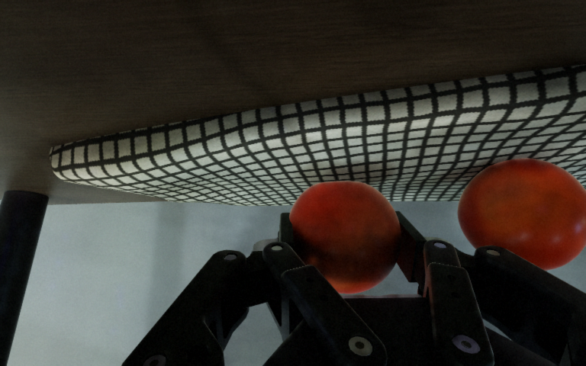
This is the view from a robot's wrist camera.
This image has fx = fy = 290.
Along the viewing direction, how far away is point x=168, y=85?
0.115 m.

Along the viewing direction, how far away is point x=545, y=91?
0.110 m.

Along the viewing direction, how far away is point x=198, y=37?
0.093 m.

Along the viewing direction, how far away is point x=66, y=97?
0.121 m.

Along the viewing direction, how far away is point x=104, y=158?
0.149 m.

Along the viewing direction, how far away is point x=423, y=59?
0.105 m.

